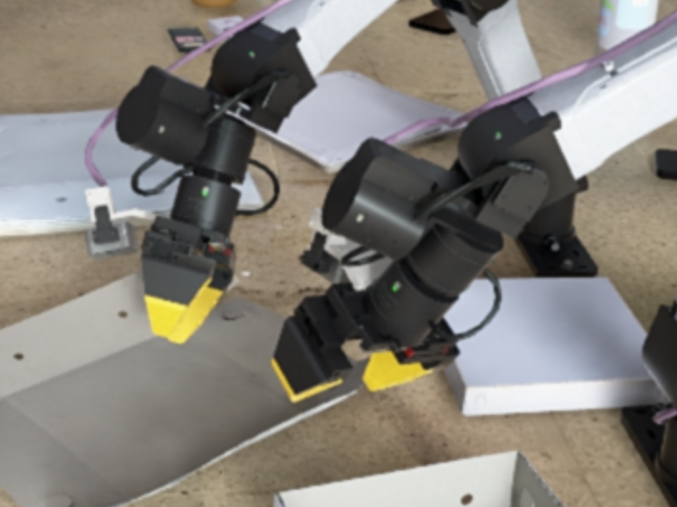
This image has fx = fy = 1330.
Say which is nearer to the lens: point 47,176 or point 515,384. Point 515,384
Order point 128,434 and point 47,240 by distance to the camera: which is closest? Point 128,434
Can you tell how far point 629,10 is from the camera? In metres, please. 2.02 meters
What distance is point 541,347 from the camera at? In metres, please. 1.27 meters
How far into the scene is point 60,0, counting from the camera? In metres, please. 2.32 meters
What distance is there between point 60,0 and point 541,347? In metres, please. 1.35 meters
